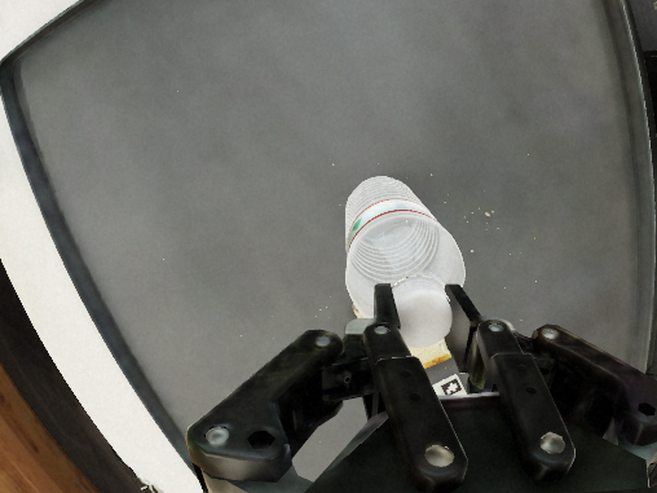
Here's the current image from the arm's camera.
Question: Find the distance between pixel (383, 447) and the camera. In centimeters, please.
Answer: 7.9

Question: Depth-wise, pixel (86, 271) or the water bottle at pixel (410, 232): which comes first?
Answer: water bottle at pixel (410, 232)

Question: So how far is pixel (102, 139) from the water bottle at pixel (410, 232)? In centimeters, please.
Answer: 32.0

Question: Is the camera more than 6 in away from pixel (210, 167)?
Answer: Yes

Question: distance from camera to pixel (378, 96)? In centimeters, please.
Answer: 32.0

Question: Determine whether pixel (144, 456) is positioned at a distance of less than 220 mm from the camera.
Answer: No

